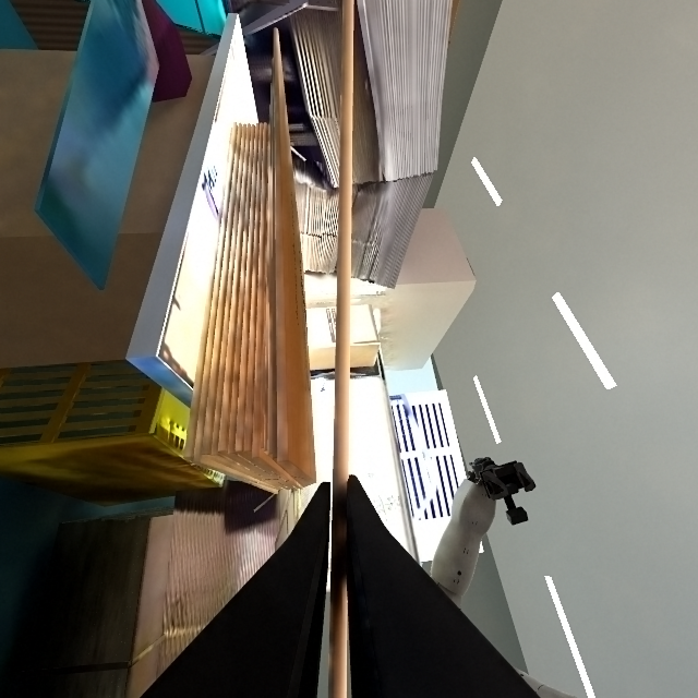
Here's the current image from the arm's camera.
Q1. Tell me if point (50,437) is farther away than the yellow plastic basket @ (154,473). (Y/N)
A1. N

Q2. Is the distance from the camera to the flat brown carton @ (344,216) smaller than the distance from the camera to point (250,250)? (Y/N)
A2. Y

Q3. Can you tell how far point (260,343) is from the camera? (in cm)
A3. 24.8 centimeters

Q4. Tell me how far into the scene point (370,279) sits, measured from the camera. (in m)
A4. 1.279 meters

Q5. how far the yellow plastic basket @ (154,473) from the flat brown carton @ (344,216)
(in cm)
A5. 66.7 centimeters

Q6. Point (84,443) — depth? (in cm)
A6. 43.6 centimeters

